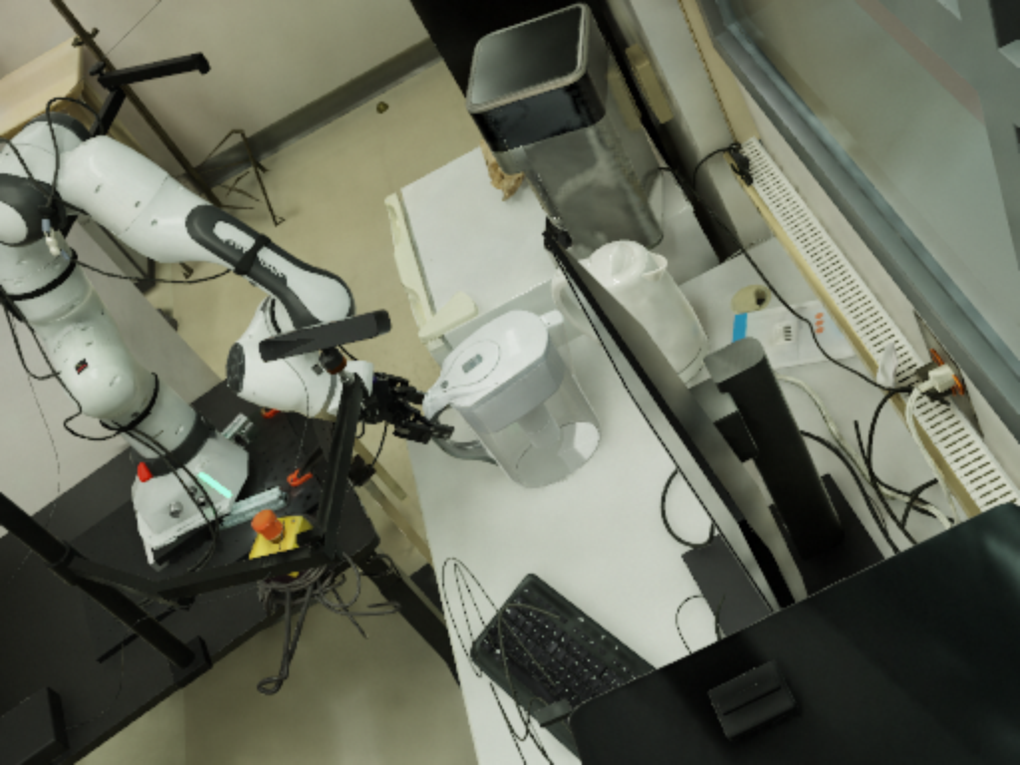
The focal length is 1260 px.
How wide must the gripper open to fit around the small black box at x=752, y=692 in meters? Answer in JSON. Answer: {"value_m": 0.06}
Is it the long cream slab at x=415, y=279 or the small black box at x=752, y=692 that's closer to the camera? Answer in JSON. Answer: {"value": "small black box"}
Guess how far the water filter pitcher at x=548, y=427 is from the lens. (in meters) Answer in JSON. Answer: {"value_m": 1.93}
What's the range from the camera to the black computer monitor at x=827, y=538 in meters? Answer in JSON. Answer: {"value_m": 1.70}
